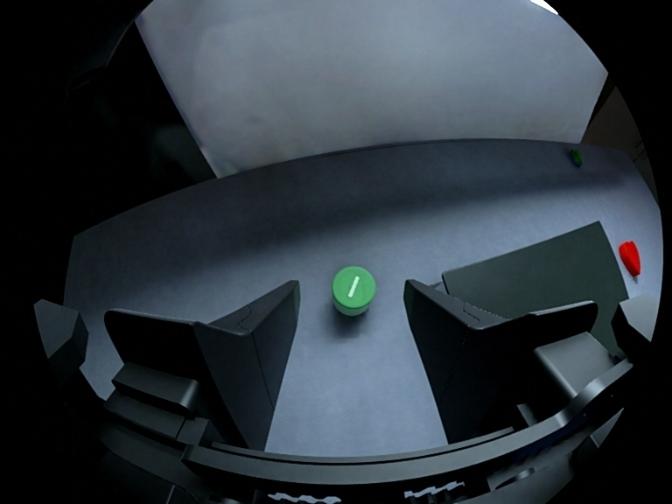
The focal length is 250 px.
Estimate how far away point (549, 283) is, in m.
0.146
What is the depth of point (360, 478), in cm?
2.3
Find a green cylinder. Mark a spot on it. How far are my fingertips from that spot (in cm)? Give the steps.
Where the fingertips would meet: at (352, 291), depth ≈ 11.1 cm
Green cylinder: at (346, 291), depth ≈ 15.5 cm
Forward = object depth - fingertip depth = 15.5 - 11.1 = 4.4 cm
Right of the fingertips ≈ -0.1 cm
Down from the fingertips ≈ 0.7 cm
Distance = √(forward² + right² + down²) = √(4.4² + (-0.1)² + 0.7²) = 4.5 cm
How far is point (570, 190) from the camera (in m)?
0.231
